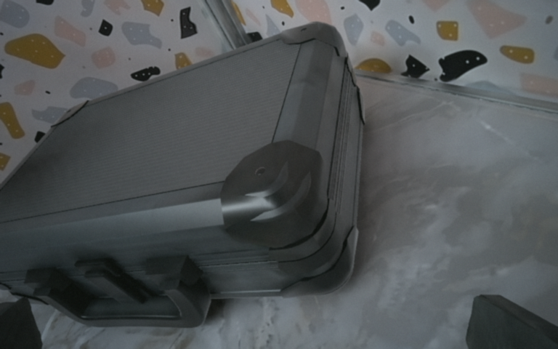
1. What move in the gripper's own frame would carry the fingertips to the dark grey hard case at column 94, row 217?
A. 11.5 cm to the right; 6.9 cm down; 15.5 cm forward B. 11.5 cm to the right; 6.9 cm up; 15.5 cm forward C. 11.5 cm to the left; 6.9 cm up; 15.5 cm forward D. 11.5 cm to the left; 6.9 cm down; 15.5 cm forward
D
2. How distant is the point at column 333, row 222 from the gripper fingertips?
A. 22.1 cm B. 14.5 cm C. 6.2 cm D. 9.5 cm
B
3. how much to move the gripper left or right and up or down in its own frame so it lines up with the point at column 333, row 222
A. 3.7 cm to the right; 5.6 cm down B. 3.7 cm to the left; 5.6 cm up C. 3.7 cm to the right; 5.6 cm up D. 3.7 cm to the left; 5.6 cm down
A
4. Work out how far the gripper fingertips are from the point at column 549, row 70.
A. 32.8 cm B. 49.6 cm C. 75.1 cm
A
